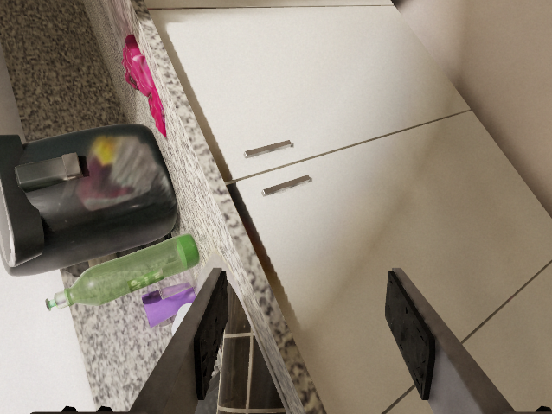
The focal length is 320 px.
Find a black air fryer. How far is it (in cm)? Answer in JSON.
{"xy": [37, 224], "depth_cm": 61.6}
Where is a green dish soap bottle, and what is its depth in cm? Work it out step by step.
Position in the image: (123, 281)
Edges: (124, 255), (138, 290)
Apparent size = sqrt((138 - 124)^2 + (290 - 255)^2) = 38 px
Real size: about 7.9 cm
Distance = focal length * real size / apparent size = 320 * 7.9 / 38 = 66.5 cm
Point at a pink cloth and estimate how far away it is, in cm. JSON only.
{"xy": [131, 49], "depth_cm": 67.1}
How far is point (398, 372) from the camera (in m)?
0.516
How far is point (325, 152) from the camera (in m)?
0.670
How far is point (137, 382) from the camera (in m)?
0.873
